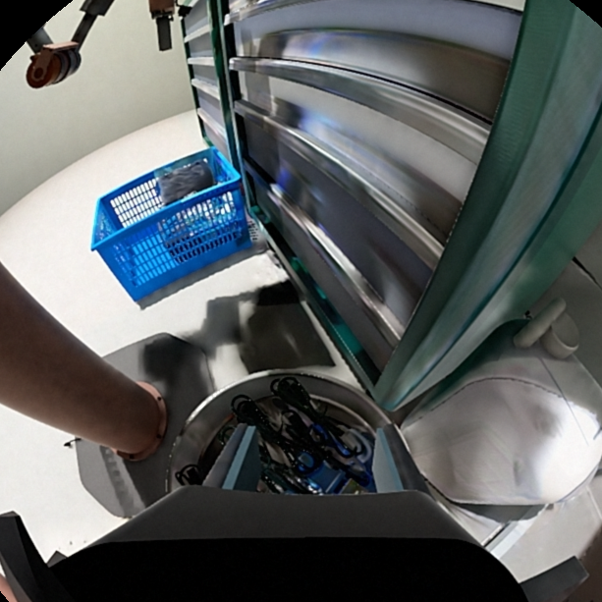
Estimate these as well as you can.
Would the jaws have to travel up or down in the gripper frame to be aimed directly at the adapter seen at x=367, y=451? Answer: Down.
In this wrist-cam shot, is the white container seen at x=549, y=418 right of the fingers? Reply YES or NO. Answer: YES.
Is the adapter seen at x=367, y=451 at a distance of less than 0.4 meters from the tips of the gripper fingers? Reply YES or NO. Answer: YES.
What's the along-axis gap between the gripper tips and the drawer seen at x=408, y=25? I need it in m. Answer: 0.078 meters.
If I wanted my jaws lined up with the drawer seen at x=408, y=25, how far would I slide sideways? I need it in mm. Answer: Right: 68 millimeters.
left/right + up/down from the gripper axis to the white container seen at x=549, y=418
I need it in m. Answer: Right: 0.252 meters, down: 0.079 meters.
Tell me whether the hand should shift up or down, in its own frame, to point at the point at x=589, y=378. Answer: Down.
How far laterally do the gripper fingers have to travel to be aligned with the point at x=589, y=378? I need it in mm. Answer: Right: 353 millimeters.
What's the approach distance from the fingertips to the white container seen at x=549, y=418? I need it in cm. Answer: 11.5 centimeters.
